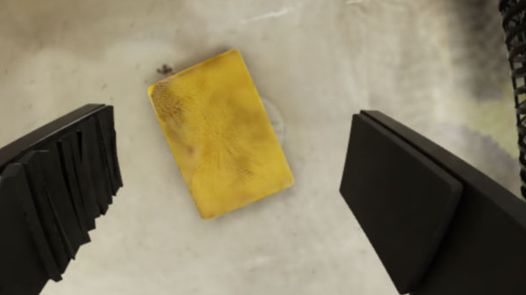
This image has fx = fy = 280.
How far does the arm still need to advance before the fingertips are even with pixel 224,60?
Answer: roughly 11.9 cm
how far do the fingers have to go forward to get to pixel 249,196
Answer: roughly 9.0 cm
For alignment with pixel 187,73, what lateral step should the arm take?
Answer: left 3.2 cm
Determine whether the gripper is lined up with pixel 224,60 to a tolerance of 0.9 cm. Answer yes or no.
Answer: no
